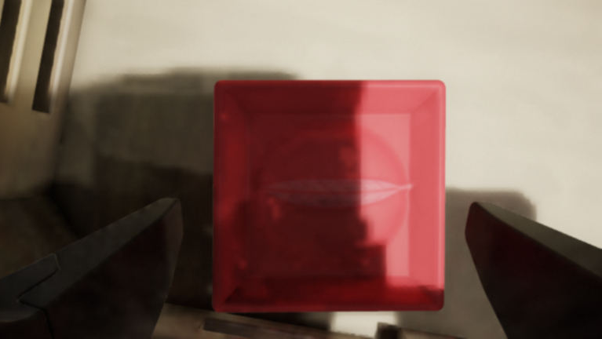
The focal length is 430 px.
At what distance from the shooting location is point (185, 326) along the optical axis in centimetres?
13.4

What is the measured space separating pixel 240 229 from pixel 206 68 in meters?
0.074

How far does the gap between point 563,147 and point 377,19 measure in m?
0.080

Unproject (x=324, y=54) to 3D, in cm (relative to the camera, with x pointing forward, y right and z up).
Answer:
(15.4, 0.8, 4.1)

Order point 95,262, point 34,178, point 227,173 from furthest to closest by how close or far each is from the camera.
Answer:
point 34,178 → point 227,173 → point 95,262

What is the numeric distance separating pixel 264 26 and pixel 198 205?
0.067 meters

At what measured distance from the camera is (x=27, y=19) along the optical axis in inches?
4.88

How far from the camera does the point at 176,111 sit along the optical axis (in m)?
0.152

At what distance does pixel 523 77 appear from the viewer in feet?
0.507

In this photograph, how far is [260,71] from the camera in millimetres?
153

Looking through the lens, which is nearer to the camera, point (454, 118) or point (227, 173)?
point (227, 173)

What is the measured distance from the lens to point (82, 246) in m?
0.077

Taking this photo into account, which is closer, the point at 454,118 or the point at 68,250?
the point at 68,250

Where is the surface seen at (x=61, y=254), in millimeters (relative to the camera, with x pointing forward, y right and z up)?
(73, -40, -14)

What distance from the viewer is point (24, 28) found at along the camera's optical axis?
12.4 cm

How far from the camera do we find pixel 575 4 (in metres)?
0.155

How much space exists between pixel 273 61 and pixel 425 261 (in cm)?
8.8
